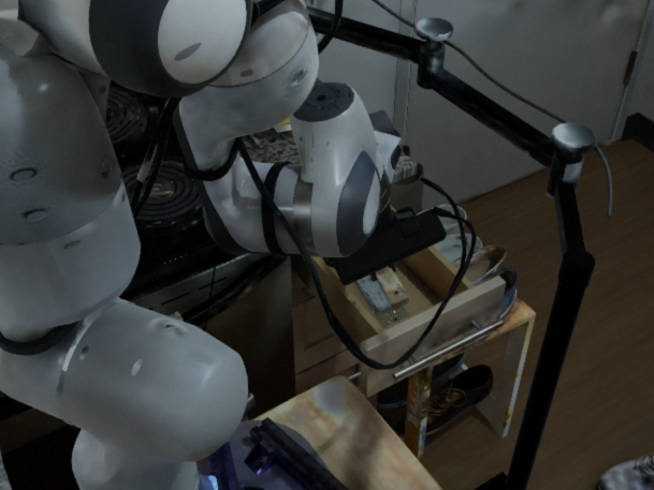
Operator: camera to the black shoe at x=476, y=390 distance pls
Roughly is fine.
Robot: 1.9 m
Operator: camera to the surface at x=517, y=11 distance pls
Roughly is fine.
Robot: 2.3 m
Operator: camera to the surface at x=478, y=390 distance pls
Roughly is fine.
Robot: 1.9 m
Operator: camera to the surface at x=305, y=405 distance pls
Roughly is fine.
Robot: 1.1 m
Operator: camera to the surface at x=610, y=41 distance pls
Roughly is fine.
Robot: 2.6 m
Operator: camera to the surface at x=554, y=135 distance pls
Roughly is fine.
Robot: 0.8 m
